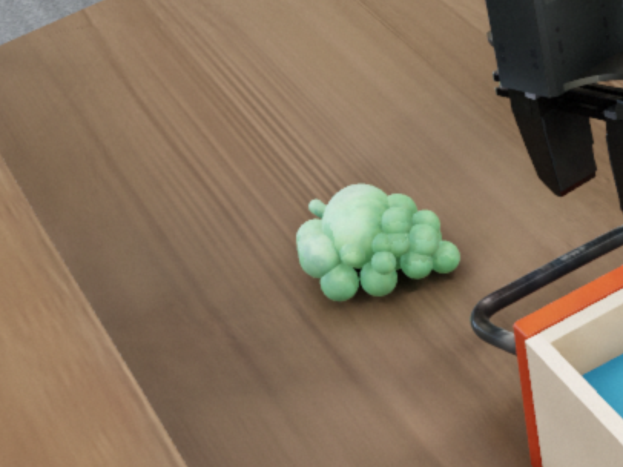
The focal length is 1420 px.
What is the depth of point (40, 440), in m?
0.494
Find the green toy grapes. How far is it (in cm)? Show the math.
Pixel: (333, 246)
Opposite edges: (301, 264), (437, 215)
Apparent size = √((437 - 301)² + (264 - 215)²) = 145 px
Real size ≈ 7.0 cm
Depth = focal length · real size / apparent size = 1420 · 7.0 / 145 = 68.6 cm
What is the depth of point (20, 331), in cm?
53.9
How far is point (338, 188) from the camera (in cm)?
75.9
